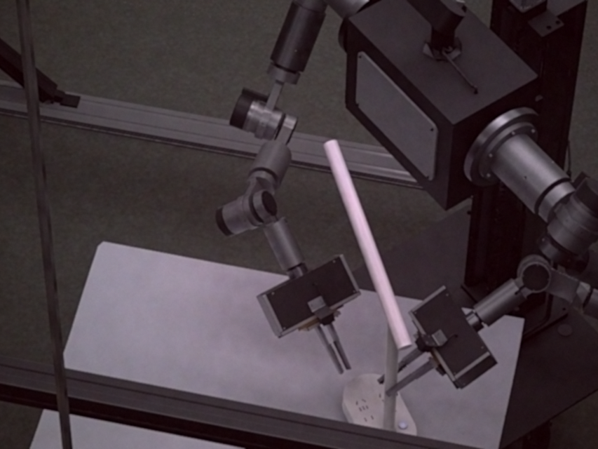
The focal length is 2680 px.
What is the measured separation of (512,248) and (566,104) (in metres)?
0.34

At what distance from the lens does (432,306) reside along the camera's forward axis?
14.906 feet

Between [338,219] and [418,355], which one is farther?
[338,219]

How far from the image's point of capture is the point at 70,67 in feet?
19.93

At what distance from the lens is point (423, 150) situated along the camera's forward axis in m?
4.50

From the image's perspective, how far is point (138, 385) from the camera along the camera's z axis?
3167mm

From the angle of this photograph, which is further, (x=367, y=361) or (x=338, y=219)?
(x=338, y=219)

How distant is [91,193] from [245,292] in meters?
1.04

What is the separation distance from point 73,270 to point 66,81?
0.54 m

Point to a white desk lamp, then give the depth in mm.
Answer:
[371,397], 4698 mm

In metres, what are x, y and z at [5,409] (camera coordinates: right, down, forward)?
(-0.602, 0.379, 5.500)

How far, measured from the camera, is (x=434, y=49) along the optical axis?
445.1 centimetres

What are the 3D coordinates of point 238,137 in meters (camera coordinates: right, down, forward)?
(-0.135, -0.191, 5.928)

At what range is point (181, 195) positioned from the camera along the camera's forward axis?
230.38 inches

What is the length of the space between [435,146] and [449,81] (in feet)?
0.37

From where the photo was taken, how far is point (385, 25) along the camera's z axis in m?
4.50

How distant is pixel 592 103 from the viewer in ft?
19.78
